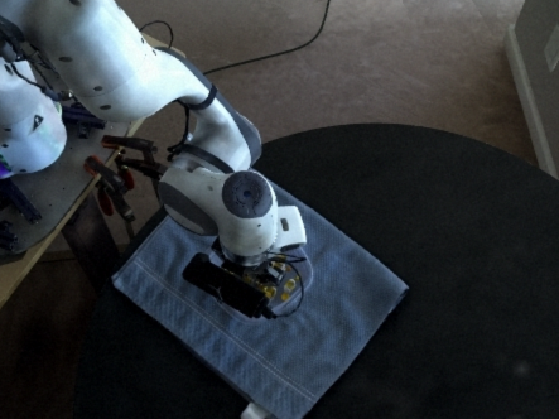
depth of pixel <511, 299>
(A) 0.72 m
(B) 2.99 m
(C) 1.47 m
(C)
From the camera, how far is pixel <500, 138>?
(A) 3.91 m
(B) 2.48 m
(B)
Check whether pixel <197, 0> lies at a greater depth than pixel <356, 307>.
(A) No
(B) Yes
(B)
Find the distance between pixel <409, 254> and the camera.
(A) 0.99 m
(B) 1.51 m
(B)
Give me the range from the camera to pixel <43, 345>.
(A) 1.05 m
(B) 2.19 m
(B)
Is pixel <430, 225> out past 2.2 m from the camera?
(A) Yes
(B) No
(B)
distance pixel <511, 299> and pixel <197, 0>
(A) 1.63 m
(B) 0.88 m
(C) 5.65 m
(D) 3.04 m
(A)
